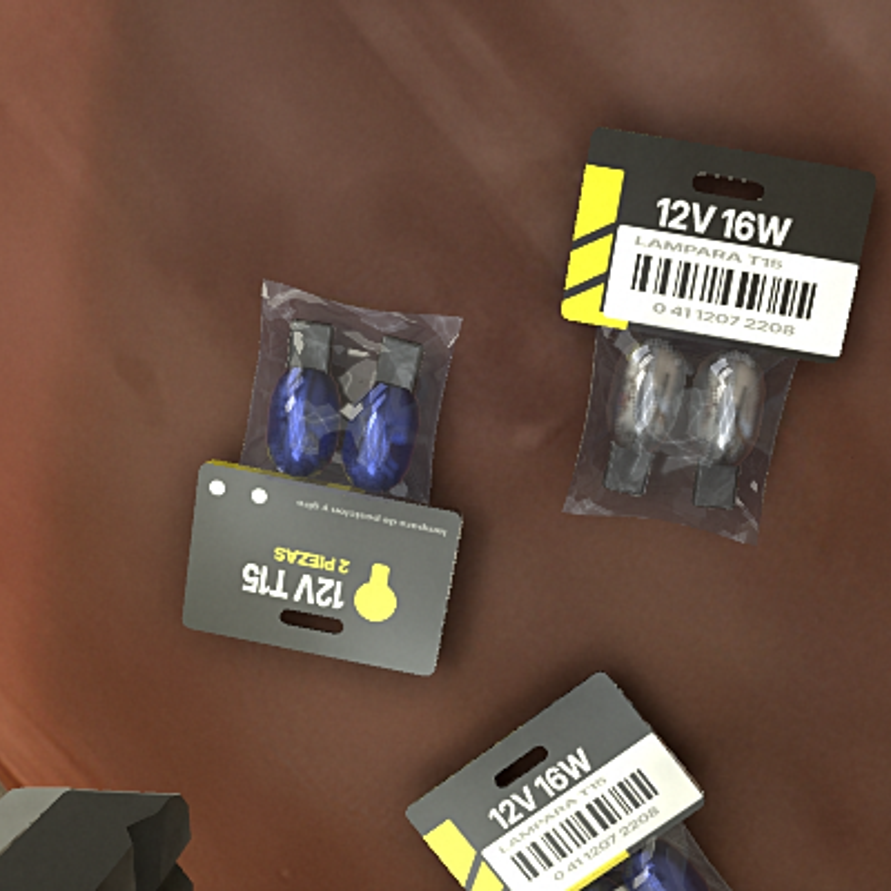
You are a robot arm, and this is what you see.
Query: How far is the packet at (x=713, y=284) from the end effector fingertips?
a: 63 mm b: 128 mm c: 531 mm d: 261 mm
Result: b
Query: what's the in-plane offset to the spot at pixel (x=90, y=350) from the tool tip's line
a: 109 mm to the left / 42 mm down b: 109 mm to the left / 42 mm up c: 109 mm to the right / 42 mm up d: 109 mm to the right / 42 mm down
Result: b
Query: As viewed from the wrist camera, by how much is the spot at pixel (x=359, y=16) above or below the gripper's line?
a: 111 mm down b: 111 mm up
Result: b
